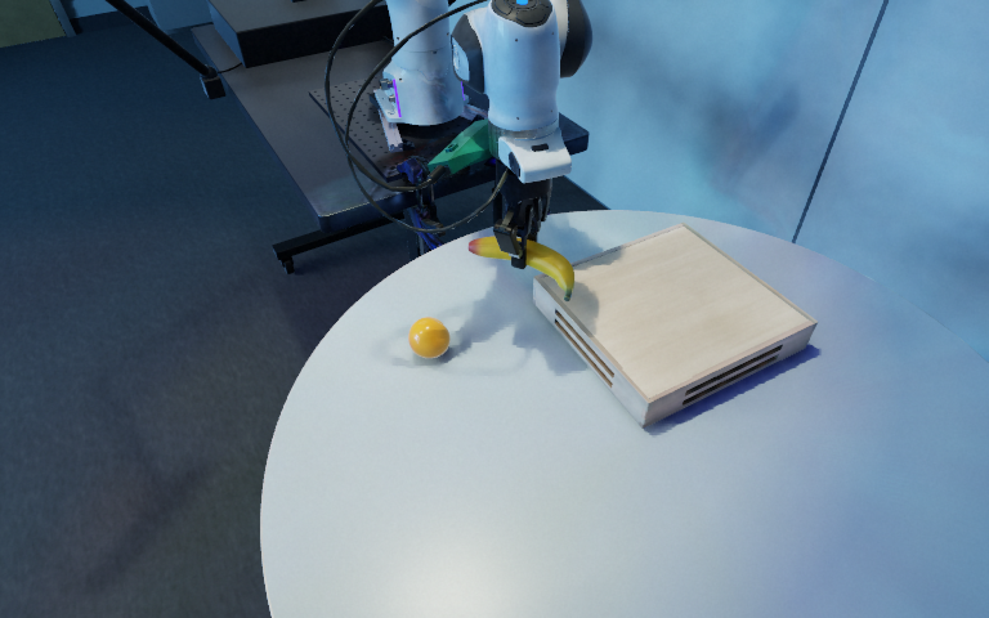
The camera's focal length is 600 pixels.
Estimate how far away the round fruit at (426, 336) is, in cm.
87.8
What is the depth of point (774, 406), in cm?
80.9
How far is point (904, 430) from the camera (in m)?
0.776
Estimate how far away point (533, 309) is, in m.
0.958
